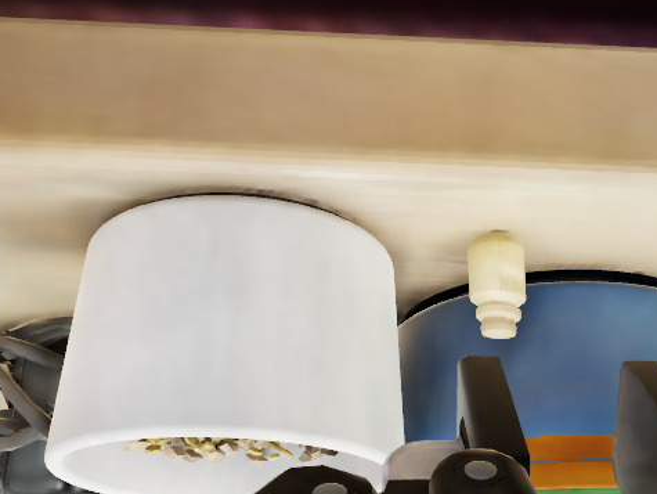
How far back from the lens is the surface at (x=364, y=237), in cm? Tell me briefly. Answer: 22.4 cm.
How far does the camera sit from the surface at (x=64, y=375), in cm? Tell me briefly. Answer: The depth is 21.5 cm.
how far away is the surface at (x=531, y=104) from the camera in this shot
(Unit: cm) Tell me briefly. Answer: Roughly 21.5 cm from the viewpoint.
